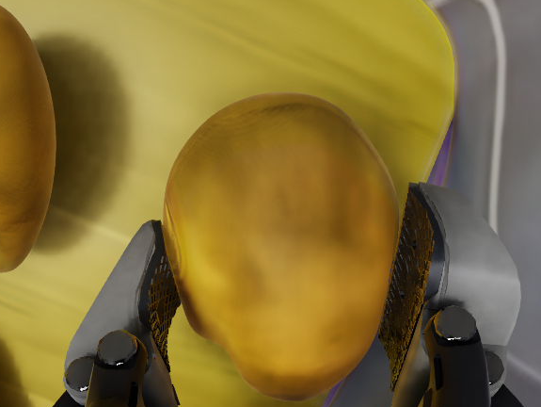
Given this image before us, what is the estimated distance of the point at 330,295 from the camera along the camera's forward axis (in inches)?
3.83

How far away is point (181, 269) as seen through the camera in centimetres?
11.8

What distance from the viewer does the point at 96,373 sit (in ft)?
0.251

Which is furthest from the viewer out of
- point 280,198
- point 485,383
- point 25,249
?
point 25,249

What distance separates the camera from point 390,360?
12.6 centimetres

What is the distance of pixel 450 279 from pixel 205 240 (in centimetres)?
5.2

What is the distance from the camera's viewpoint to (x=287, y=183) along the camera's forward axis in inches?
3.75

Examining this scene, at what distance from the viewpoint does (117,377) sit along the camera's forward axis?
0.076 m

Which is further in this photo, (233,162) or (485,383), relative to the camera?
(233,162)

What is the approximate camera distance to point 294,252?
9.4 centimetres

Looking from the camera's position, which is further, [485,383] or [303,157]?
[303,157]

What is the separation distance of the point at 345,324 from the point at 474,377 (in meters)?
0.039

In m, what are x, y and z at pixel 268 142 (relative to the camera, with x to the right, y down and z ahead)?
(0.000, -0.013, 0.099)

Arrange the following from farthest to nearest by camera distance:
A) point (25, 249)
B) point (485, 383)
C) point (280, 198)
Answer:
point (25, 249) → point (280, 198) → point (485, 383)

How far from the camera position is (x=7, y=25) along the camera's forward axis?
0.334 feet

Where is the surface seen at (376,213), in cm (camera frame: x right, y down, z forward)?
(2.4, 0.2, 10.1)

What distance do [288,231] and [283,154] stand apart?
0.017 meters

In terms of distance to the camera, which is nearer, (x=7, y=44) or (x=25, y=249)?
(x=7, y=44)

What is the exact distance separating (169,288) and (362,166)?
0.188 ft

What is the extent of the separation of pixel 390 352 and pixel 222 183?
0.070 meters

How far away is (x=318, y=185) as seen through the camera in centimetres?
9.7

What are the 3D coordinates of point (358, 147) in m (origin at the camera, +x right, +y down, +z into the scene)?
(0.020, -0.013, 0.106)

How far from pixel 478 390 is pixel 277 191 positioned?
54 millimetres
